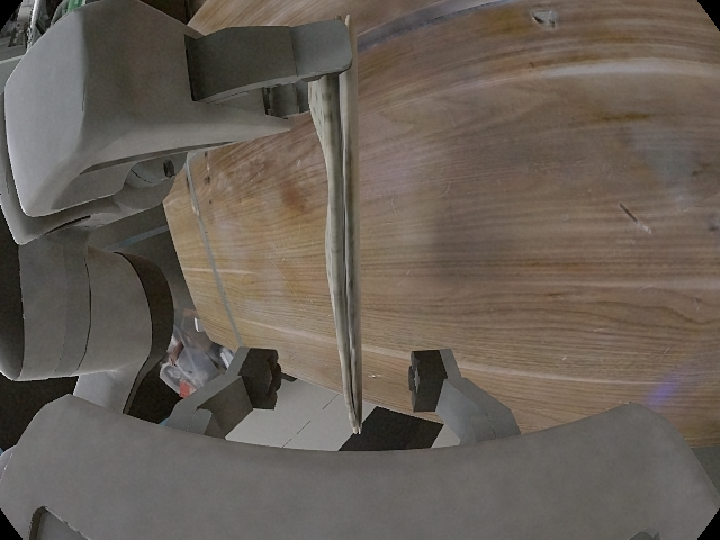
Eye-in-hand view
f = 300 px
Can you tell if the white pouch at [340, 123] is more than 0.2 m away from the camera? Answer: no
Where along the depth axis is point [372, 95], counting from the camera (m)? Tell me briefly. Answer: 0.254 m or so.
Estimate the distance from the camera to point [176, 11]. Answer in m. Tell me briefly. Answer: Its depth is about 0.370 m.
I want to know how far the white pouch at [340, 123] is from point [372, 95]. Answer in m. Tell me briefly. Answer: Roughly 0.200 m.
the depth at point [362, 226] (m)? Tell me briefly. Answer: Its depth is about 0.320 m.
Estimate depth: point [95, 377]. Answer in m. Tell me briefly. Answer: I'd say 0.179 m.
Point [119, 279] is how far from the camera (m)? Tell me briefly. Answer: Looks like 0.158 m.
How far apart, point to point, are point [119, 279] and point [95, 377] (m)? Tell me briefly. Answer: They're about 0.116 m apart.
